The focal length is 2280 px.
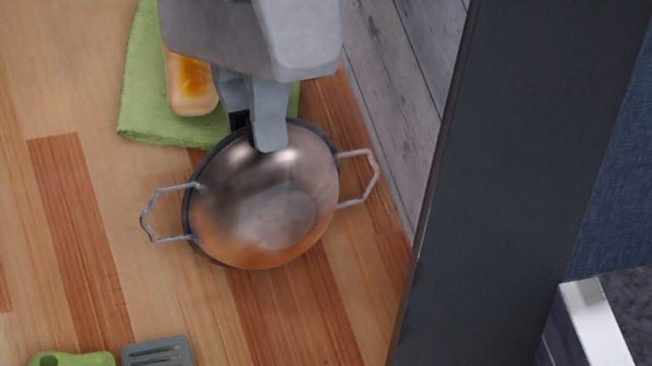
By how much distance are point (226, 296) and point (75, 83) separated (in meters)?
0.177

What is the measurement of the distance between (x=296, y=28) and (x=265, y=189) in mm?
128

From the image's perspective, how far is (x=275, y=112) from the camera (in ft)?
4.014

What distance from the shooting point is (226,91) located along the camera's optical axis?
126.6cm

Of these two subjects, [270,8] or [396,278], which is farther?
[396,278]

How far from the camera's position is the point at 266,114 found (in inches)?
48.11

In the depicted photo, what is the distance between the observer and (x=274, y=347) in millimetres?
1273

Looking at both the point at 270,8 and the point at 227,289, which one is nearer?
the point at 270,8

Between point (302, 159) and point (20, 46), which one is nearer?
point (302, 159)

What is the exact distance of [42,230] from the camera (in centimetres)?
130.5

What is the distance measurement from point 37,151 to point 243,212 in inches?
6.33

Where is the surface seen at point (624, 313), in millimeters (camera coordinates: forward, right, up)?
(2053, 269, -117)

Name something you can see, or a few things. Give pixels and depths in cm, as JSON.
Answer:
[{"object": "round metal container", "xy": [222, 215], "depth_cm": 124.4}]

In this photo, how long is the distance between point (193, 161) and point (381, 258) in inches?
5.01

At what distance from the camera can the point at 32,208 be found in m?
1.313

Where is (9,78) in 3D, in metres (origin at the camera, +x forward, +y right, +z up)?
(1.370, -0.190, 0.063)

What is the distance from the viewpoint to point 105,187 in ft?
4.357

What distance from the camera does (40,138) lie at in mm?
1345
